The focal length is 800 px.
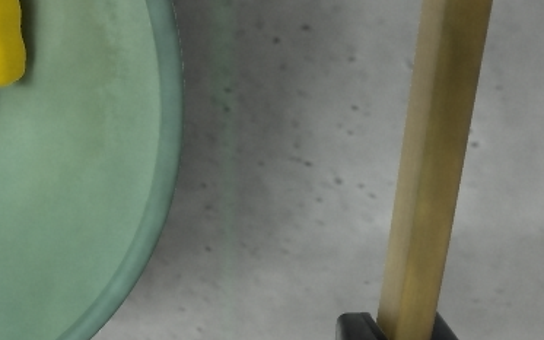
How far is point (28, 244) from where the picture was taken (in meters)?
0.193

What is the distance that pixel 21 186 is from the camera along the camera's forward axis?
20.4 centimetres

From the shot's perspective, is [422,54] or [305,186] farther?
[305,186]

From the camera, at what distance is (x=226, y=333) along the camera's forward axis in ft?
0.919

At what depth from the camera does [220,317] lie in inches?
10.88

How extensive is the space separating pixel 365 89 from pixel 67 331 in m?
0.116

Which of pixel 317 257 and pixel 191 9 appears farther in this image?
pixel 317 257

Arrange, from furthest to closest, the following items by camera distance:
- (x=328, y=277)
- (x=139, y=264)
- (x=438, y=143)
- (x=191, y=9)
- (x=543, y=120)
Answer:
(x=328, y=277) > (x=543, y=120) > (x=191, y=9) > (x=139, y=264) > (x=438, y=143)

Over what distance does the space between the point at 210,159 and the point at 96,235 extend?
76 millimetres

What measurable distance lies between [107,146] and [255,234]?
9.0 centimetres

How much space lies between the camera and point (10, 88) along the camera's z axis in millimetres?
211

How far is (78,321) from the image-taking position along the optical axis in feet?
0.538

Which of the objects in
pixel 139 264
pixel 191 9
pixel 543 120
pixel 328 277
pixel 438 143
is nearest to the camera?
pixel 438 143

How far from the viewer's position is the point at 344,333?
0.154m

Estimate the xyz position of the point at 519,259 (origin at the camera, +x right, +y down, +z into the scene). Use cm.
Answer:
(8.2, 3.0, 27.3)

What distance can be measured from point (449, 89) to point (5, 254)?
0.404 feet

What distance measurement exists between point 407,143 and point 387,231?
0.129 metres

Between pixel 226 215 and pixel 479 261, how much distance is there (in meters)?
0.086

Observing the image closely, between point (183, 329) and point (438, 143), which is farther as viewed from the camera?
point (183, 329)

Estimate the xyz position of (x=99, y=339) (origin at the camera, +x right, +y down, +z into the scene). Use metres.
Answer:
(-0.061, 0.060, 0.277)

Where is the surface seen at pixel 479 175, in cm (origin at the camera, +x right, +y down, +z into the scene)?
(6.4, 0.2, 25.6)

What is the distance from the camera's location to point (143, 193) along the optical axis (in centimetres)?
15.4

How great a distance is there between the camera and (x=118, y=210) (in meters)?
0.167
